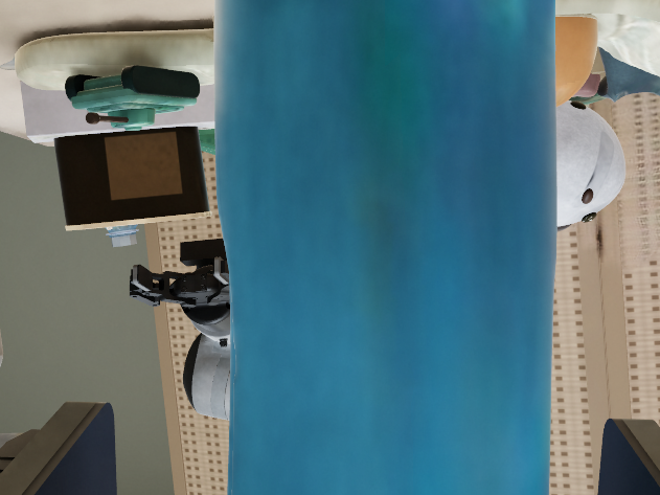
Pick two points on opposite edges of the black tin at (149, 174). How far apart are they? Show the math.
True size: about 9.4 cm
Edge pixels: (60, 184), (203, 169)
Size in pixels = sqrt((203 - 60)^2 + (184 - 169)^2) = 144 px
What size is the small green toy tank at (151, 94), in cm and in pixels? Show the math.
True size: about 6.4 cm
Edge pixels: (74, 108), (199, 86)
Size in pixels = sqrt((199 - 74)^2 + (108 - 86)^2) = 127 px
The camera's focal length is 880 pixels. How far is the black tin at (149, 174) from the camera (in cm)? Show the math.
Distance = focal length * true size / size in pixels = 880 * 9.4 / 144 = 57.4 cm
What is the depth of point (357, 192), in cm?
12.9
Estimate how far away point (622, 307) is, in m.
1.465
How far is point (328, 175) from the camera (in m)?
0.130
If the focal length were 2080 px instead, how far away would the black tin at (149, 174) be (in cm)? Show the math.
Distance = focal length * true size / size in pixels = 2080 * 9.4 / 144 = 135.8 cm
